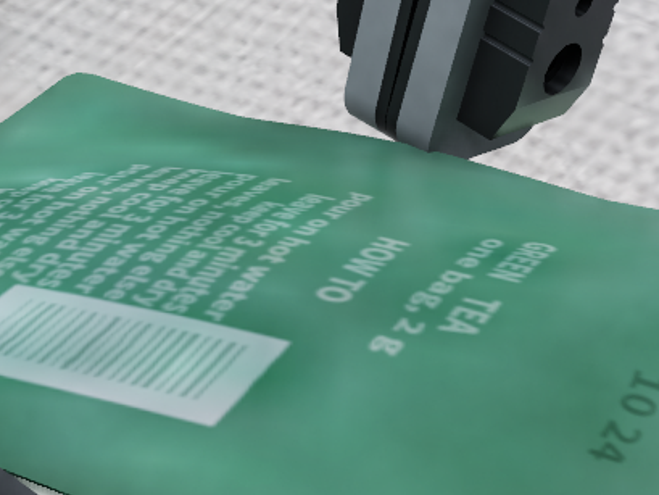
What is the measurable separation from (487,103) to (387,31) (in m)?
0.014

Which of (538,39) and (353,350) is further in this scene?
(538,39)

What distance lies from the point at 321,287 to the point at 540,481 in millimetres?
32

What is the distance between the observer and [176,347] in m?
0.164

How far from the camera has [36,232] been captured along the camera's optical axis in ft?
0.599

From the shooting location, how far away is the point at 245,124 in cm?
22.5

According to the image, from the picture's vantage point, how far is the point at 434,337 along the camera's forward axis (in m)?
0.169

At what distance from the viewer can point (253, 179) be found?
0.199 m

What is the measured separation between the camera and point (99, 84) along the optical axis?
233mm

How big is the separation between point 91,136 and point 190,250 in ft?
0.148

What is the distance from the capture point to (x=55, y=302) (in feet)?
0.557

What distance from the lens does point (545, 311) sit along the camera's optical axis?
175 millimetres

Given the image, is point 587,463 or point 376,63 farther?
point 376,63

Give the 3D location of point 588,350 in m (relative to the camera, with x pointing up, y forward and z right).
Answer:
(-0.009, 0.171, 0.023)

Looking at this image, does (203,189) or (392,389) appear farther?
(203,189)

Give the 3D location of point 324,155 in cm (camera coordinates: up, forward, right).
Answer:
(1.0, 21.1, -0.1)

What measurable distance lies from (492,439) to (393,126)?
7.0 cm
